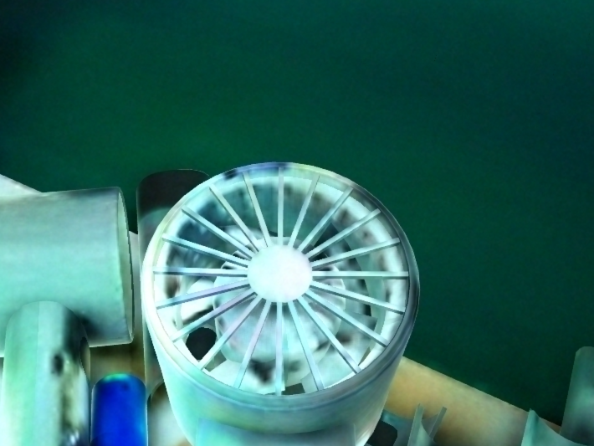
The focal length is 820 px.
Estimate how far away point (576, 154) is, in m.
0.38
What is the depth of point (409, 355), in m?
0.31
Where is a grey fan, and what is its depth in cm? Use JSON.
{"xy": [288, 294], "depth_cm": 16.2}
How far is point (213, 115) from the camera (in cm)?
39.9
